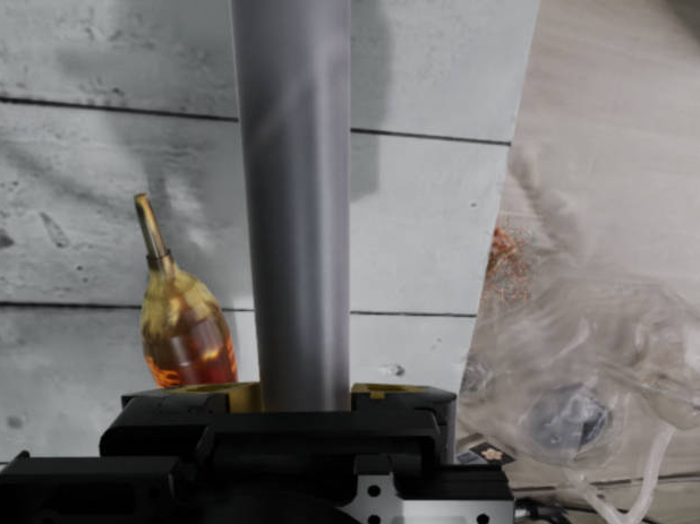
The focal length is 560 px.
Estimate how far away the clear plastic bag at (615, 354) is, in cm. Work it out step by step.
Real span: about 24.9 cm
Opposite edges: (544, 462), (662, 285)
Span in the image = sqrt((662 - 544)^2 + (462 - 285)^2) = 213 px
Distance = focal length * real span / span in the image = 560 * 24.9 / 213 = 65.5 cm
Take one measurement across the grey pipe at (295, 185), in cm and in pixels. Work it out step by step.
Real span: about 2.9 cm
Opposite edges: (243, 185), (350, 185)
Span in the image = 350 - 243 = 107 px
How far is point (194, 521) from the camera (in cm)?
9.8
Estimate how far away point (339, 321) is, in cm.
16.5
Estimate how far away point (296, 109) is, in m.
0.134
